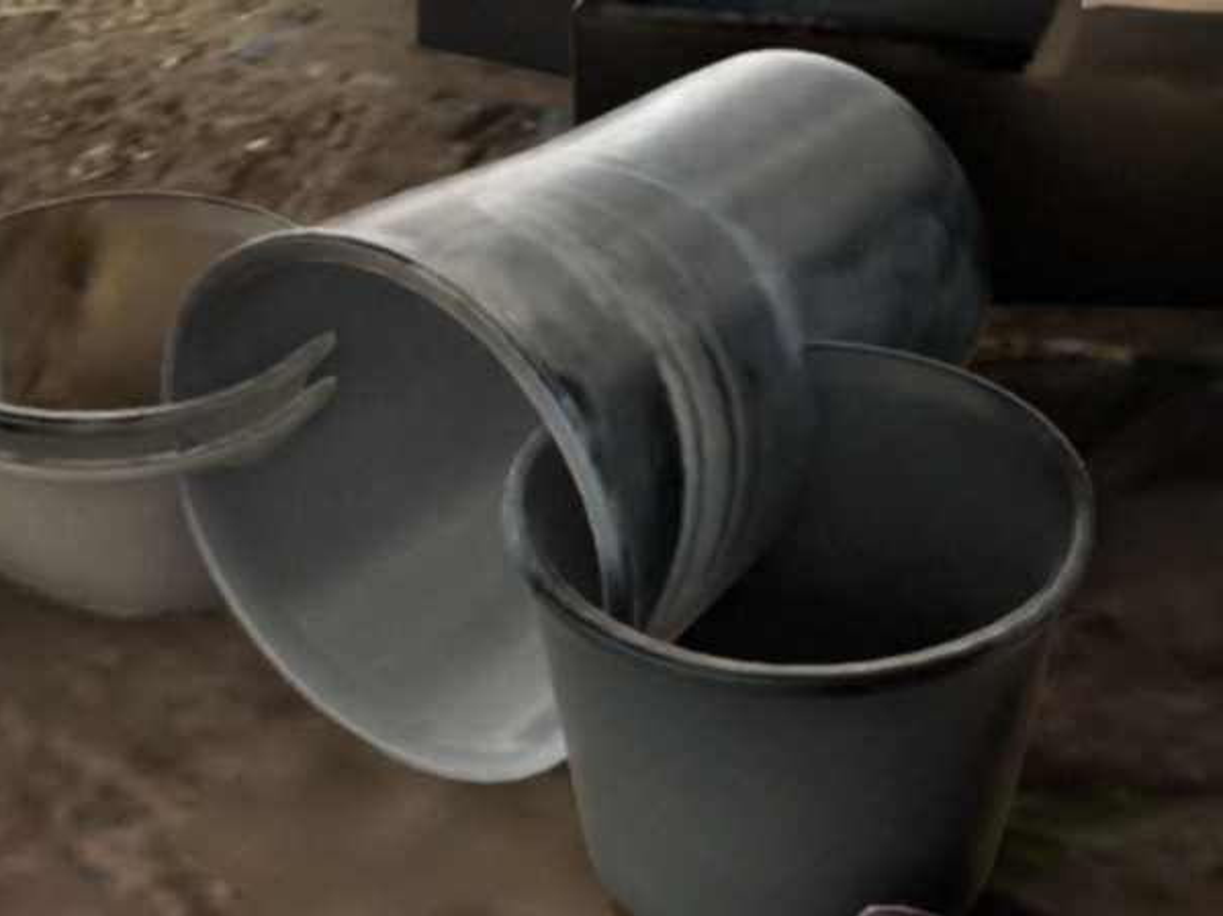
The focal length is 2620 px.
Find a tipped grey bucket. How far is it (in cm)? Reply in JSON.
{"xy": [714, 258], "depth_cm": 55.8}
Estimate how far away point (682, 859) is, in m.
0.52
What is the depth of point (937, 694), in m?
0.49
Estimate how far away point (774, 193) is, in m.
0.58
